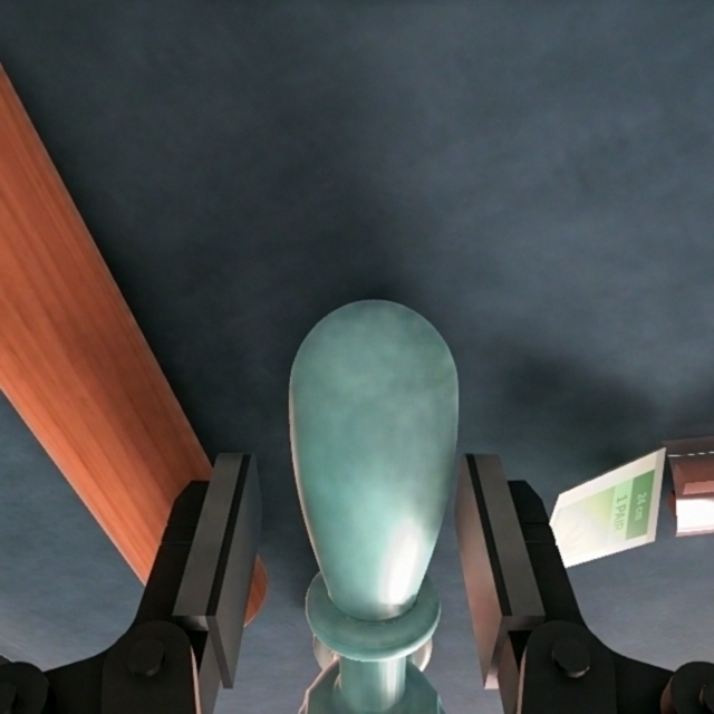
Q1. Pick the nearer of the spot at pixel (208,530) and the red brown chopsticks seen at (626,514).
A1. The spot at pixel (208,530).

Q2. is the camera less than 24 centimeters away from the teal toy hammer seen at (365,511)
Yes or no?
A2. Yes.

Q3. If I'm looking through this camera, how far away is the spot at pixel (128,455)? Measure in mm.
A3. 113 millimeters.

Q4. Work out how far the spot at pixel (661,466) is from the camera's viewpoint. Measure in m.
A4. 0.14 meters.

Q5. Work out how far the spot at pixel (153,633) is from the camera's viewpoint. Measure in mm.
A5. 89 millimeters.

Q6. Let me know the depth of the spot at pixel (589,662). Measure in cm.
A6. 8 centimeters.

